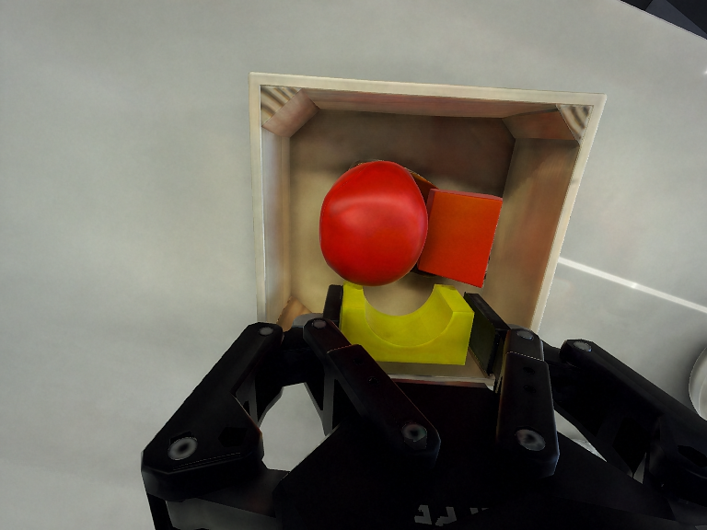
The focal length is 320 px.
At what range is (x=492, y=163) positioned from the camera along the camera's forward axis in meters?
0.181

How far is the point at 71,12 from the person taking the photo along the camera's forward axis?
6.45 inches

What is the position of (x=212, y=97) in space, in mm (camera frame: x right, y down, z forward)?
(-77, -92, 176)

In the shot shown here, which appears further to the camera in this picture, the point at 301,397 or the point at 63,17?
the point at 301,397

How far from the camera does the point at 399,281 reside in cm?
20.5

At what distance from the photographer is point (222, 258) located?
20.6cm

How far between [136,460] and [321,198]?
0.870 ft

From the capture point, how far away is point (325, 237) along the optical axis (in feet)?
0.449

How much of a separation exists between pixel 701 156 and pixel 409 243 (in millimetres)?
188

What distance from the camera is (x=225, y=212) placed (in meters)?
0.196

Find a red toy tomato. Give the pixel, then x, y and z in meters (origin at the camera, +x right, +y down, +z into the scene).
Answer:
(354, 229), at (0.001, -0.015, 0.136)

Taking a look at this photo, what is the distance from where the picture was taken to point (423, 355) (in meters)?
0.154

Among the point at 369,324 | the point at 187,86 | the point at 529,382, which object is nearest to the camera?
the point at 529,382

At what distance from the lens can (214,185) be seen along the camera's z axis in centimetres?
19.1

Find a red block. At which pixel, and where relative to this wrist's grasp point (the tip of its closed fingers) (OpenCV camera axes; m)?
[467, 248], offset (0.028, -0.027, -0.023)

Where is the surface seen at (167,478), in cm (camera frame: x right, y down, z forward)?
(-3.7, 4.2, 6.3)

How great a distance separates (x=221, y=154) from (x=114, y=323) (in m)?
0.142

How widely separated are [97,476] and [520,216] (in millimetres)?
376

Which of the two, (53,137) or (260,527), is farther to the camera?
(53,137)
